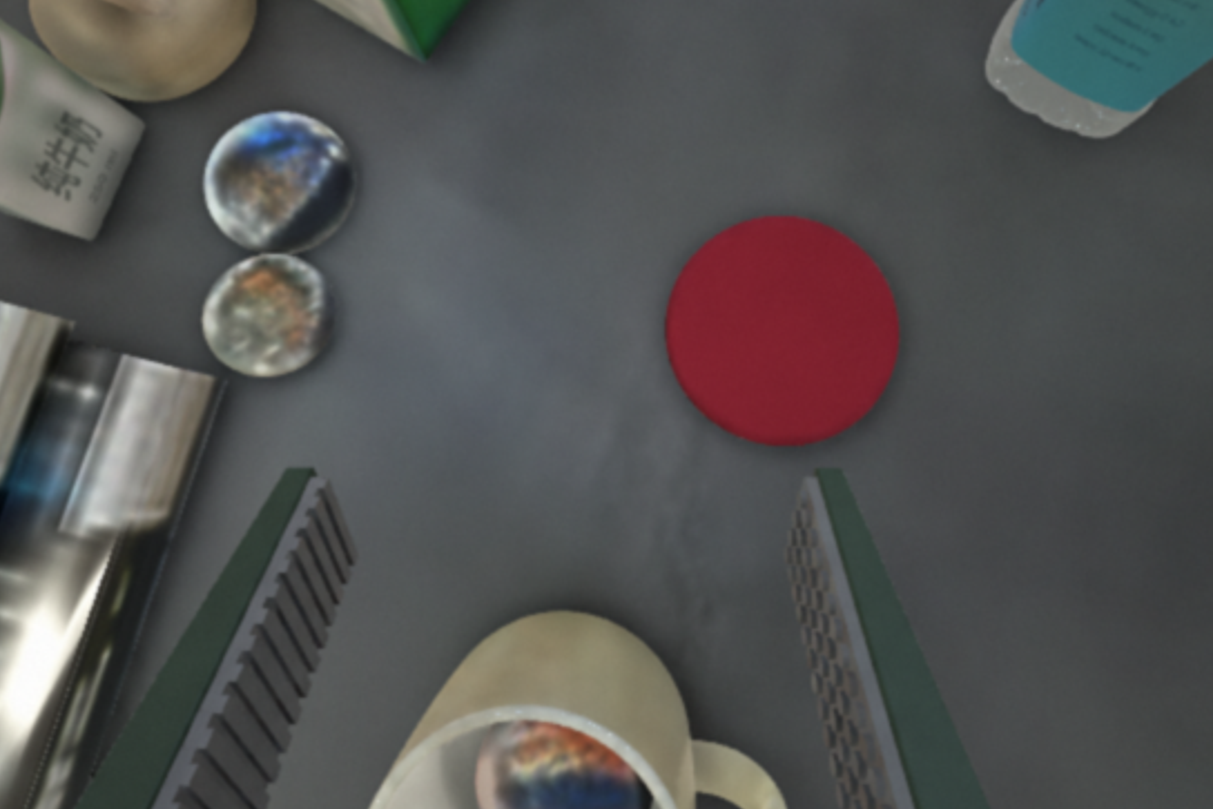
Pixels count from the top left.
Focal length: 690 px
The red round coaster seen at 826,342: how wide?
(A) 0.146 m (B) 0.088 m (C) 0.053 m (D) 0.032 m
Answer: (B)
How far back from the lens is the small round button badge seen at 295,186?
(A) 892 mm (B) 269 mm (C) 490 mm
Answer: (B)
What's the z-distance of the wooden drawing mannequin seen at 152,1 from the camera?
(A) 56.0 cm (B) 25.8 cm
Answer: (B)
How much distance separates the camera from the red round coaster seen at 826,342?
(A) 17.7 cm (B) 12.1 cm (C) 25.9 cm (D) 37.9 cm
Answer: (C)
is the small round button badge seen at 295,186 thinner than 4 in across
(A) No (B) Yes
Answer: (B)
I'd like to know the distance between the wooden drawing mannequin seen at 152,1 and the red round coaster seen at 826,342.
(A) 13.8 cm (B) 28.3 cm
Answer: (B)
